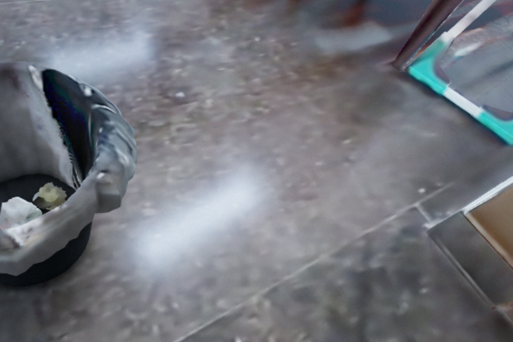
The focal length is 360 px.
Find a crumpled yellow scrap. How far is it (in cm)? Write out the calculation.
Pixel: (46, 198)
Endpoints: (42, 208), (58, 187)
Apparent span = √((58 - 42)² + (208 - 187)²) = 26 px
True span ≈ 4.1 cm
Depth = focal length · true span / apparent span = 360 · 4.1 / 26 = 56.8 cm
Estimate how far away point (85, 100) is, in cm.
44.9
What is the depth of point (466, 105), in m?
1.041
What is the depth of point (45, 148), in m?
0.551
